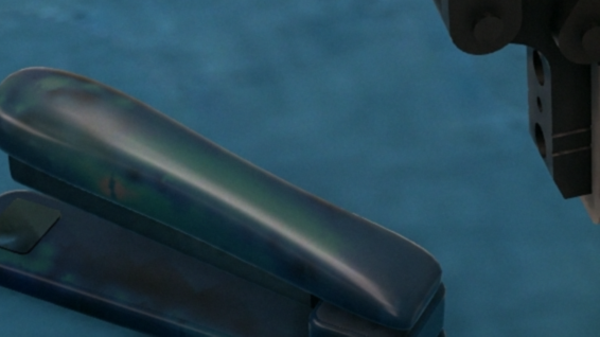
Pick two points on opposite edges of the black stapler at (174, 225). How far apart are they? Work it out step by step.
Physical span ≈ 11.1 cm
Endpoints: (9, 170), (445, 317)
Span in pixels = √((445 - 9)² + (317 - 170)²) = 460 px
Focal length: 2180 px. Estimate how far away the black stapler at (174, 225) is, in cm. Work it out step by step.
Depth = focal length · physical span / span in pixels = 2180 · 11.1 / 460 = 52.6 cm
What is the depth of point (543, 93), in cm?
37.2
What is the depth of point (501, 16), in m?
0.347
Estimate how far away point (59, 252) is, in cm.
53.4
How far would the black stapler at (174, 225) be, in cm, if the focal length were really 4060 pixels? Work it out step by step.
Depth = focal length · physical span / span in pixels = 4060 · 11.1 / 460 = 98.0 cm
